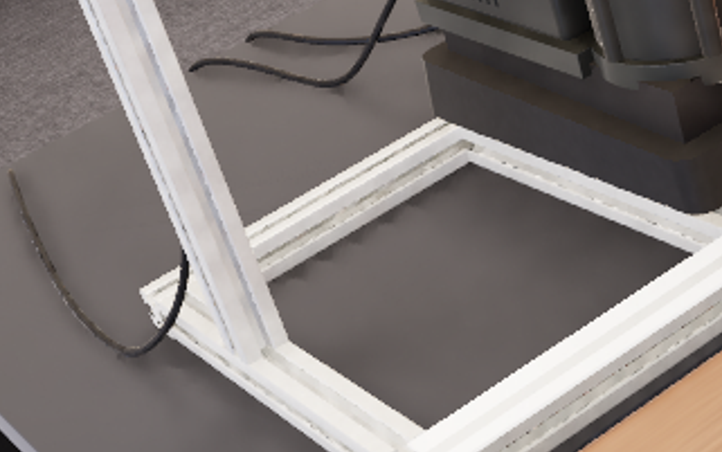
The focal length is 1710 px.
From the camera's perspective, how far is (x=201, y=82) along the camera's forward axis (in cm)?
101.0

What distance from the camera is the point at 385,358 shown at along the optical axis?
0.69 meters

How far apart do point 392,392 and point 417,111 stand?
0.822 ft

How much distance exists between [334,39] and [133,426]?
0.35 metres

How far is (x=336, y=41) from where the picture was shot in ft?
3.24

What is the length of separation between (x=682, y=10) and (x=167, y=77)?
199mm

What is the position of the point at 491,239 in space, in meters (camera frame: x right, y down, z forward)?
(0.057, 0.006, 0.745)

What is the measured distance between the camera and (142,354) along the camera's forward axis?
740 millimetres

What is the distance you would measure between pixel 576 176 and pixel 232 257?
16.1 cm

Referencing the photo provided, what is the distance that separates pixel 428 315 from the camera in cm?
70.7

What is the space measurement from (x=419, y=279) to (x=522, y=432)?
0.15 meters

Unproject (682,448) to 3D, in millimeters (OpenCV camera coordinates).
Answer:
(105, 73, 553)

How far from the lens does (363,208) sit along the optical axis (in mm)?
795

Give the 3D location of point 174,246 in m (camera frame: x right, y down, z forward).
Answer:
(-0.091, 0.010, 0.835)

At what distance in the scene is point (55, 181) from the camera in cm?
94.9

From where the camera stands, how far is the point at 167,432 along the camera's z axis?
69.2 cm

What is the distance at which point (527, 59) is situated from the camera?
74.0 cm
